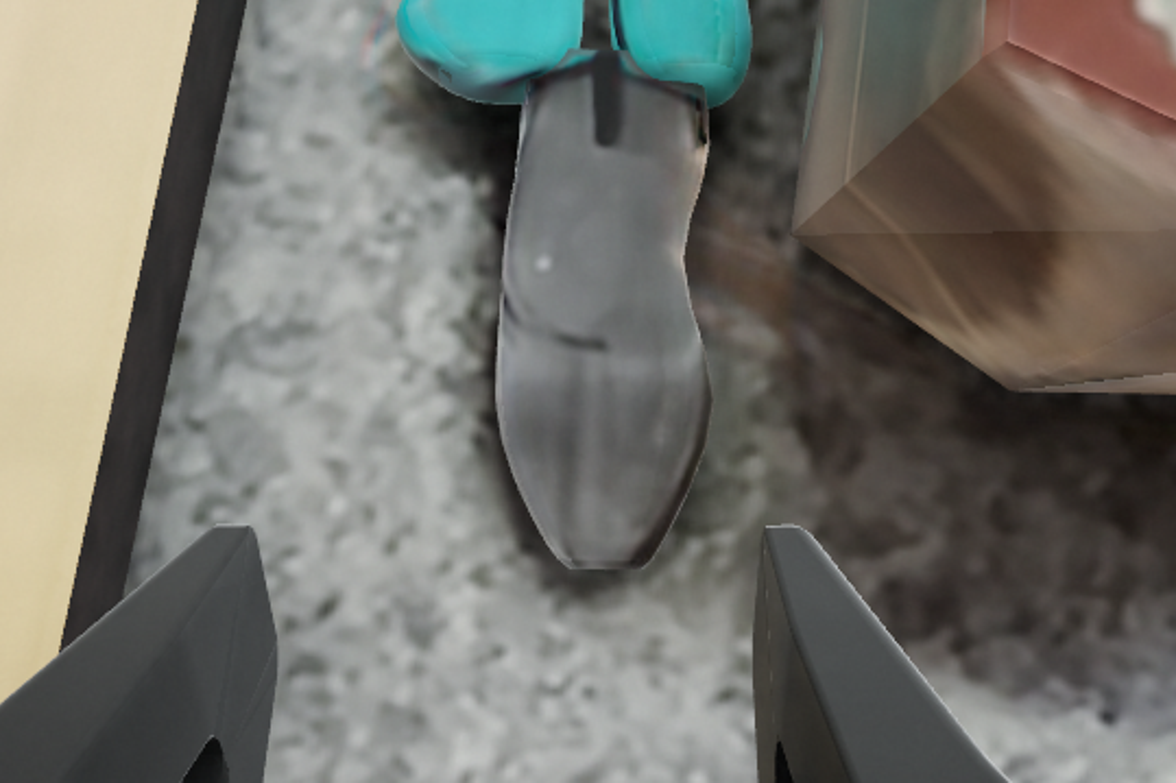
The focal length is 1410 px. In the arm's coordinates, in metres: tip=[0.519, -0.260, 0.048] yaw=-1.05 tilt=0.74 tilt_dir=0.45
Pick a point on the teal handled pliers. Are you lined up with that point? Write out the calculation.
Teal handled pliers: pixel (607, 123)
Spot straight below the gripper: (515, 563)
Offset right in the image: about 0.009 m
Offset up in the image: about 0.044 m
Image right, in the arm's axes = (cos(yaw), sin(yaw)) = (cos(-1.05), sin(-1.05)) = (0.498, -0.867)
Image up, in the arm's axes = (-sin(yaw), cos(yaw)) = (0.867, 0.498)
Move = offset right * image right + offset up * image up = 0.009 * (0.498, -0.867) + 0.044 * (0.867, 0.498) = (0.043, 0.014) m
Goal = tip + move = (0.519, -0.260) + (0.043, 0.014) = (0.562, -0.246) m
Distance to move = sqrt(0.043^2 + 0.014^2) = 0.045 m
Lined up (within 0.02 m)? 0.045 >= 0.02, so no
